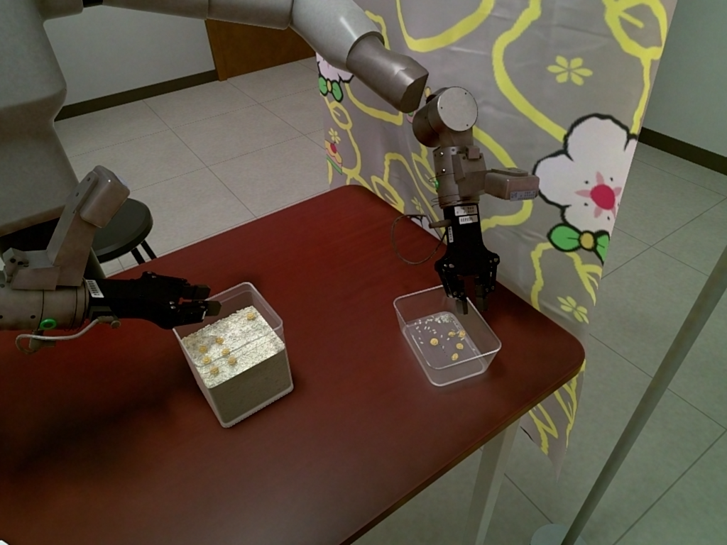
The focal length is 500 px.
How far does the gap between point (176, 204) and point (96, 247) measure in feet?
3.485

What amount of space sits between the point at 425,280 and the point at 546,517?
813mm

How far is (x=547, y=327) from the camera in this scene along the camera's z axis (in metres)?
0.742

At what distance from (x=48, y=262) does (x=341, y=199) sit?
2.043 feet

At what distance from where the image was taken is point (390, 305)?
789mm

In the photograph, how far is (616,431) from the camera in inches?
56.01

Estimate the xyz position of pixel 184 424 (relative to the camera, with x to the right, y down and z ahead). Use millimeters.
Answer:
(-229, 194, 640)

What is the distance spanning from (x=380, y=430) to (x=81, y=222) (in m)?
0.406

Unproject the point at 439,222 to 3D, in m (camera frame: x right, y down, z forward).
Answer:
(0.103, -0.068, 0.679)

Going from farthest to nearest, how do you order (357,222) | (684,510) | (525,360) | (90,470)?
(684,510) > (357,222) > (525,360) > (90,470)

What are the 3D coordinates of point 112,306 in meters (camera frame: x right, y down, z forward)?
(-0.264, 0.036, 0.527)

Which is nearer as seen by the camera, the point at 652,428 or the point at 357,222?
the point at 357,222

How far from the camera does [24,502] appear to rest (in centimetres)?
57.0

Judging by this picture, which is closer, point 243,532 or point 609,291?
point 243,532

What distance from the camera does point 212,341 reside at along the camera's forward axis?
632 mm

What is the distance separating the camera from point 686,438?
1.398m

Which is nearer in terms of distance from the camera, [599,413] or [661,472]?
[661,472]

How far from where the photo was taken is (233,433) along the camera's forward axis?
62.7 cm

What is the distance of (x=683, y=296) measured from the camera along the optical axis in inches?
71.63

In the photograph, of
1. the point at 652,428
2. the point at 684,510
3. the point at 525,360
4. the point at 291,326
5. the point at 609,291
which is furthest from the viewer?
the point at 609,291

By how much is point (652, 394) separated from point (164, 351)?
72.9cm

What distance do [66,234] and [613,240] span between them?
81.87 inches

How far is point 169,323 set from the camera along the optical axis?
0.558 meters
